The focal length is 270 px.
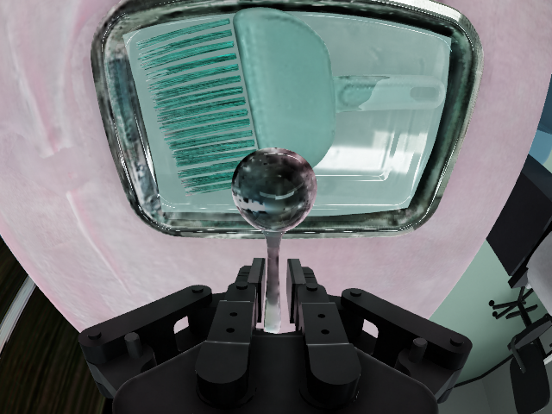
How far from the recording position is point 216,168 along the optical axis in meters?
0.190

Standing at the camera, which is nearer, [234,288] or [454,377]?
[454,377]

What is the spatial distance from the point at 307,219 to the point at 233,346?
16.2 centimetres

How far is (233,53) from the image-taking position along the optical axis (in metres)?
0.137

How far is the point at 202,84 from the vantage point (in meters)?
0.149

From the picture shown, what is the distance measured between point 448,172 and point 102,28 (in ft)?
0.859

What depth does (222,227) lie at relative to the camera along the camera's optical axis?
21.4cm

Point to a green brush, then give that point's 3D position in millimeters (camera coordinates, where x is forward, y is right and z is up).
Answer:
(291,82), at (149, 9, 75)

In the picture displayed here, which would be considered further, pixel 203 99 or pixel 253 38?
pixel 203 99

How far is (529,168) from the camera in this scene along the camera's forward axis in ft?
0.997

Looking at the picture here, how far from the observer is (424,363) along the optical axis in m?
0.067

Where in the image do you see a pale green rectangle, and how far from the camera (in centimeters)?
[386,151], 17.5 centimeters

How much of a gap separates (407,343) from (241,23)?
17.2 cm

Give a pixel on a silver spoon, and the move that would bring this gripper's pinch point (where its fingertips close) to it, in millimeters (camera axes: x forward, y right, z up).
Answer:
(277, 192), offset (-34, 0, 47)

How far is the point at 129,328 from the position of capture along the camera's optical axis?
7.2cm

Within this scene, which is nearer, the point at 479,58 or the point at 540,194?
the point at 479,58

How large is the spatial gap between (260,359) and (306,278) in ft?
0.230

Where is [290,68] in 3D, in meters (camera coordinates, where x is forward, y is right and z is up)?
(0.144, 0.008, 0.082)

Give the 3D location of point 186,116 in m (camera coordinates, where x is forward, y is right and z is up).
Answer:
(0.163, -0.059, 0.060)

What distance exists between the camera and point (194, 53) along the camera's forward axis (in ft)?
0.448
